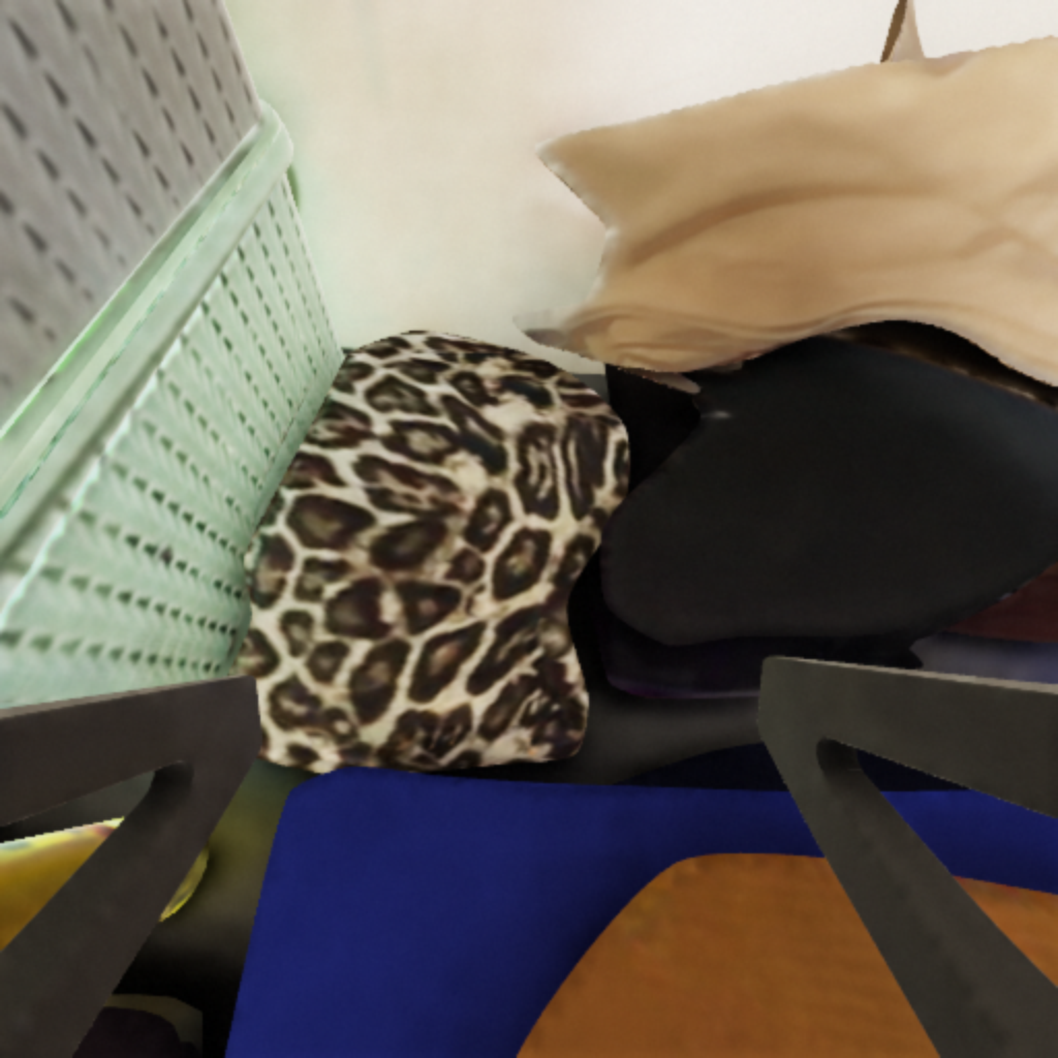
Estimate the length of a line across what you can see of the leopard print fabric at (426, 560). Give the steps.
True span ≈ 13.9 cm
Edge pixels: (256, 530), (573, 586)
Span in the image = sqrt((573 - 256)^2 + (586 - 530)^2) = 322 px
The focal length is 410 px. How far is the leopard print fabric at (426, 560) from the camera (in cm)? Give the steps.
Depth = focal length * true span / span in the image = 410 * 13.9 / 322 = 17.7 cm
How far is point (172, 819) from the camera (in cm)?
5.5
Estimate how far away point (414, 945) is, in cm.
11.9
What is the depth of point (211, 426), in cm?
16.2
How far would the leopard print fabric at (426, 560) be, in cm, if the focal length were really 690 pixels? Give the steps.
Depth = focal length * true span / span in the image = 690 * 13.9 / 322 = 29.8 cm
